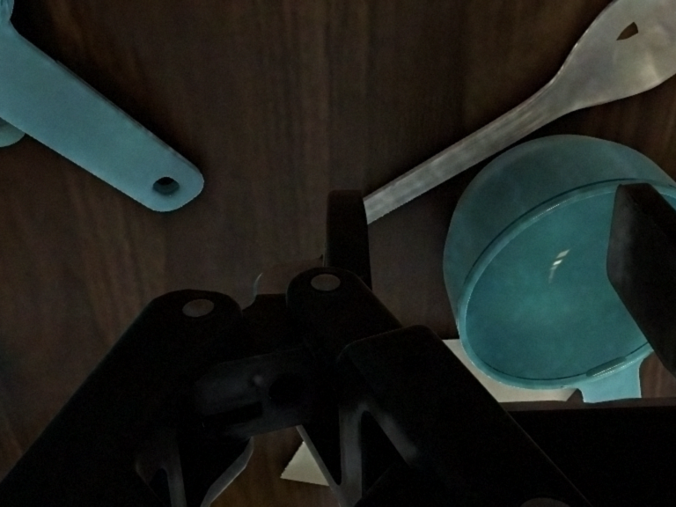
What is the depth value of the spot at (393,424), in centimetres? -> The camera sees the spot at (393,424) at a depth of 8.9 centimeters.
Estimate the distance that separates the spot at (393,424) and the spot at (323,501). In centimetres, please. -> The estimated distance from the spot at (323,501) to the spot at (393,424) is 34.2 centimeters.
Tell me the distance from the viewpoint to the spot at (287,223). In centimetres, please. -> The spot at (287,223) has a depth from the camera of 30.1 centimeters.
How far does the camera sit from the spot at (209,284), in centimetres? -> The camera sees the spot at (209,284) at a depth of 31.3 centimeters.
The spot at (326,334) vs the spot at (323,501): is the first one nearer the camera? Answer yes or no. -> Yes.
